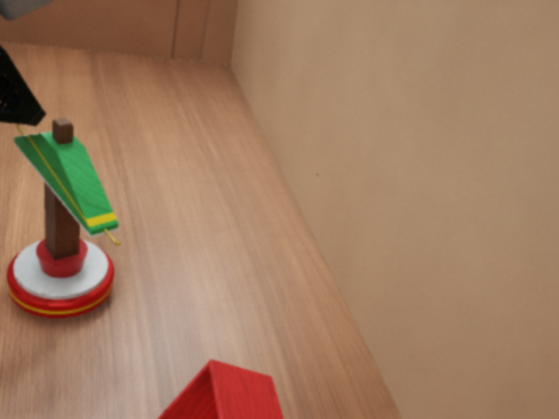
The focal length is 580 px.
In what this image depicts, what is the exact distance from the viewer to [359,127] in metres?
0.703

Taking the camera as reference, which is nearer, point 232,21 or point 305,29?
point 305,29

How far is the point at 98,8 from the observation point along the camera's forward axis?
115.6cm

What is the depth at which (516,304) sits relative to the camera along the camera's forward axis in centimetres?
45.5

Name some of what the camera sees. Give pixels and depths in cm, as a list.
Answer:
- big tree tier [64,178]: 53.4 cm
- trunk [58,235]: 59.4 cm

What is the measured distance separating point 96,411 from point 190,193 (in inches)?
15.13

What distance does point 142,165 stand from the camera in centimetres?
88.8

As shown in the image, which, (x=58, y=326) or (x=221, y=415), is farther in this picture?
(x=58, y=326)

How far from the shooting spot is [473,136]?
50.7 cm

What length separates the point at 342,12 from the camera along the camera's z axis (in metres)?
0.749

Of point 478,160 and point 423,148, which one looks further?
point 423,148

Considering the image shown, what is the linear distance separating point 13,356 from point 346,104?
472mm

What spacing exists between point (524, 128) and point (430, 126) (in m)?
0.125

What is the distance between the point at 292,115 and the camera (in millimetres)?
916

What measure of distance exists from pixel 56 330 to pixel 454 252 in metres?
0.405

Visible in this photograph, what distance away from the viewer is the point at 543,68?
1.422 ft

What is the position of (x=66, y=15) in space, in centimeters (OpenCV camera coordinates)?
(-41.9, -38.2, 114.7)

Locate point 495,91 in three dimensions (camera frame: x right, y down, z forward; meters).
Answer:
(0.179, -0.098, 0.481)
